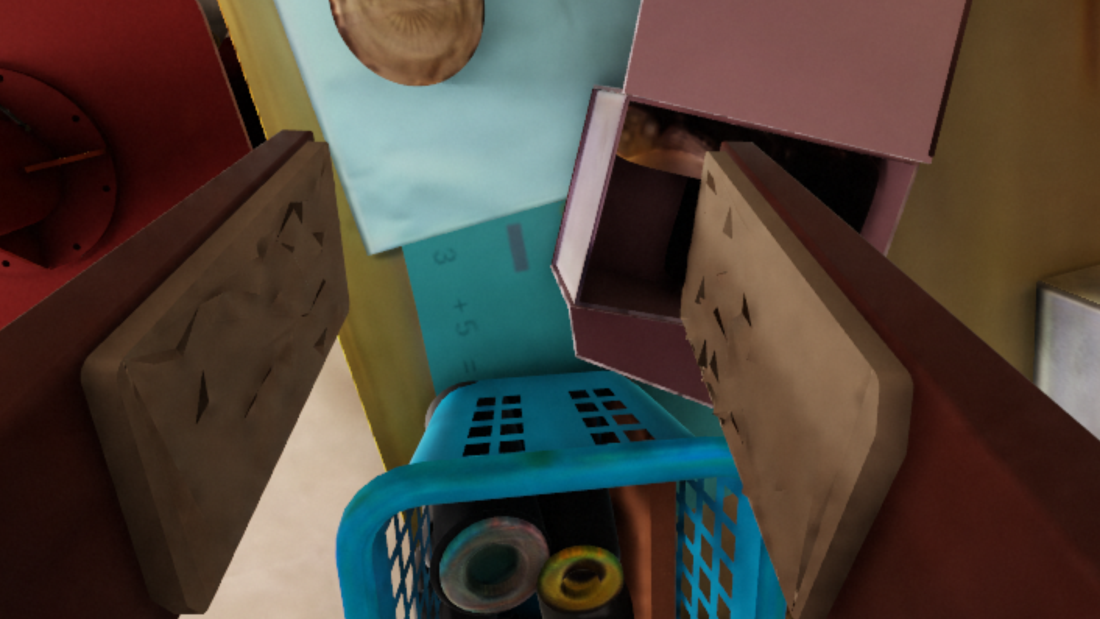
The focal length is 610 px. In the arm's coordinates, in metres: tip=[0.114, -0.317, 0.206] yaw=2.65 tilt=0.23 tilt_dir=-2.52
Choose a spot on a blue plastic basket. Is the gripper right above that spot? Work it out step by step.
Blue plastic basket: at (678, 451)
Where the gripper would land: (476, 104)
Offset right in the image: about 0.071 m
Offset up in the image: about -0.115 m
Image right, in the arm's axes = (cos(yaw), sin(yaw)) = (cos(2.65), sin(2.65)) = (-0.882, 0.472)
Image up, in the arm's axes = (-sin(yaw), cos(yaw)) = (-0.472, -0.882)
Move = offset right * image right + offset up * image up = 0.071 * (-0.882, 0.472) + (-0.115) * (-0.472, -0.882) = (-0.008, 0.135) m
Target = tip + move = (0.114, -0.317) + (-0.008, 0.135) = (0.106, -0.182) m
Distance to move = sqrt((-0.008)^2 + 0.135^2) = 0.135 m
Lined up (within 0.02 m)? 0.135 >= 0.02, so no
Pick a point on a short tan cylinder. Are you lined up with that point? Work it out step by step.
Short tan cylinder: at (426, 8)
Where the gripper would land: (476, 104)
Offset right in the image: about -0.022 m
Offset up in the image: about 0.041 m
Image right, in the arm's axes = (cos(yaw), sin(yaw)) = (cos(2.65), sin(2.65)) = (-0.882, 0.472)
Image up, in the arm's axes = (-sin(yaw), cos(yaw)) = (-0.472, -0.882)
Move = offset right * image right + offset up * image up = -0.022 * (-0.882, 0.472) + 0.041 * (-0.472, -0.882) = (0.000, -0.047) m
Target = tip + move = (0.114, -0.317) + (0.000, -0.047) = (0.114, -0.364) m
Distance to move = sqrt(0.000^2 + (-0.047)^2) = 0.047 m
Lined up (within 0.02 m)? 0.047 >= 0.02, so no
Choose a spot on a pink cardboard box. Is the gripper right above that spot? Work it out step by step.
Pink cardboard box: at (828, 66)
Where the gripper would land: (476, 104)
Offset right in the image: about 0.149 m
Offset up in the image: about 0.023 m
Image right, in the arm's axes = (cos(yaw), sin(yaw)) = (cos(2.65), sin(2.65)) = (-0.882, 0.472)
Image up, in the arm's axes = (-sin(yaw), cos(yaw)) = (-0.472, -0.882)
Move = offset right * image right + offset up * image up = 0.149 * (-0.882, 0.472) + 0.023 * (-0.472, -0.882) = (-0.142, 0.050) m
Target = tip + move = (0.114, -0.317) + (-0.142, 0.050) = (-0.028, -0.267) m
Distance to move = sqrt((-0.142)^2 + 0.050^2) = 0.151 m
Lined up (within 0.02 m)? 0.151 >= 0.02, so no
